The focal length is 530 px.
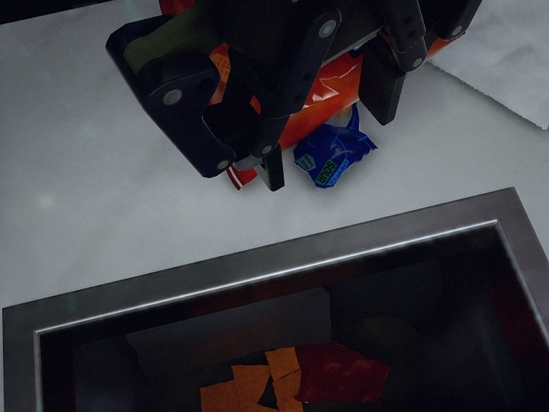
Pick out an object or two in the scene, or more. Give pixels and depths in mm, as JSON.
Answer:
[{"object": "blue crumpled wrapper", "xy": [315, 158], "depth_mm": 302}, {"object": "crumpled red wrapper", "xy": [347, 383], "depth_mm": 581}]

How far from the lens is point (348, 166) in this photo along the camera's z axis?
0.299 metres

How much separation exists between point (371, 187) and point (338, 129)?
40mm

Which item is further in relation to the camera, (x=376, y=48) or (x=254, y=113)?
(x=376, y=48)

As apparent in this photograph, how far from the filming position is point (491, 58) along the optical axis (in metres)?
0.333

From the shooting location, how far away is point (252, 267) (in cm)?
29.0

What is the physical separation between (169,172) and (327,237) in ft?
0.331

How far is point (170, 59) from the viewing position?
0.488ft

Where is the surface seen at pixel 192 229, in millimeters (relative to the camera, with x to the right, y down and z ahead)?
(-46, 14, 302)

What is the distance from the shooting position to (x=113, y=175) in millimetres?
318

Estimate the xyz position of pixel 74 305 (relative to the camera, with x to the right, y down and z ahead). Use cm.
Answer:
(-10.7, 5.3, 28.7)

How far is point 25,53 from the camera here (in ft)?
1.177

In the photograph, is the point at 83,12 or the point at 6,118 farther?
the point at 83,12

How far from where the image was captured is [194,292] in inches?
11.27

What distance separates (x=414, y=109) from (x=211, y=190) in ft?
0.435

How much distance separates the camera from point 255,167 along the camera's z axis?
24.1cm

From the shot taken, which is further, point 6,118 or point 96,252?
point 6,118

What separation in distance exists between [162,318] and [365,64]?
18.2 cm
